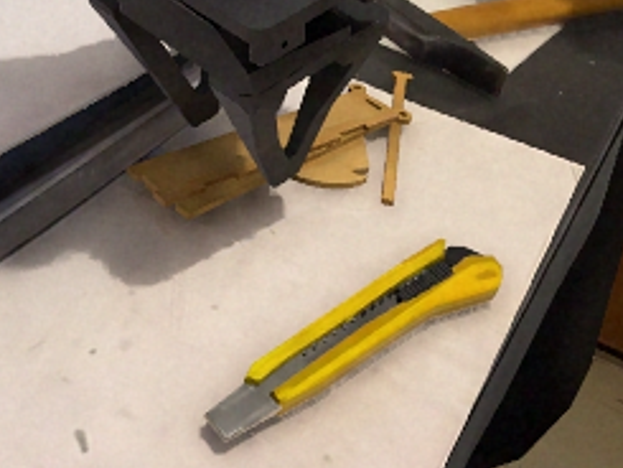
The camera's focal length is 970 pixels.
depth of the yellow utility knife at x=291, y=367 = 0.310 m
the hammer at x=456, y=29 depth value = 0.522 m
shallower of the spot at x=90, y=24 and the spot at x=151, y=270 = the spot at x=151, y=270
